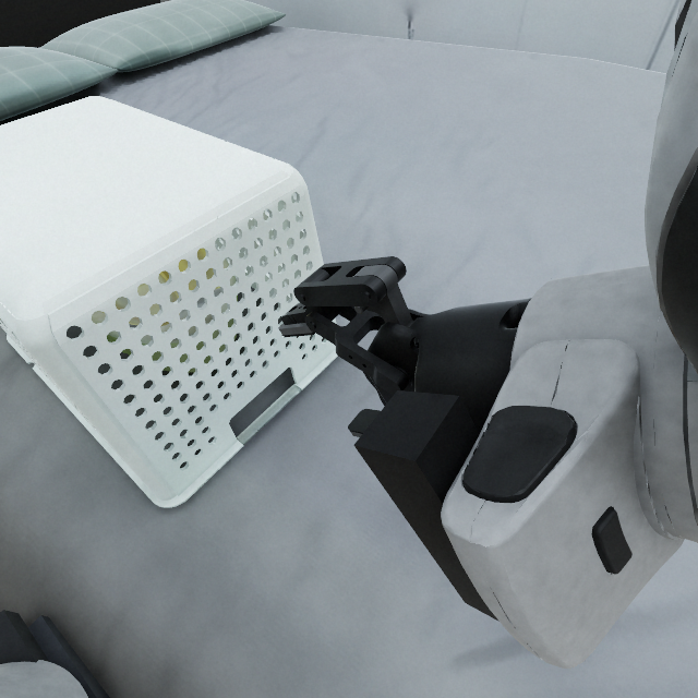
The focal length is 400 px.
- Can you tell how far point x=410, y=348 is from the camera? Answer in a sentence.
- I'd say 18.7 cm.
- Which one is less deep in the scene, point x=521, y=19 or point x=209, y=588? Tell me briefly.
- Point x=209, y=588, I think.
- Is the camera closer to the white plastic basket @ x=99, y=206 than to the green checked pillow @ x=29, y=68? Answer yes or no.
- Yes
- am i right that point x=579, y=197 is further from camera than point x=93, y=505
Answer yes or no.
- Yes
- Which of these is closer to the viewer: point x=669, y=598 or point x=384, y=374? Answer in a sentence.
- Point x=384, y=374 is in front.
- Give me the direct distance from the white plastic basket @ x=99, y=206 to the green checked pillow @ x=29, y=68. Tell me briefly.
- 110.3 cm or so.
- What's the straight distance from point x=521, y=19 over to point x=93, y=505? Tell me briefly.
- About 169.6 cm.
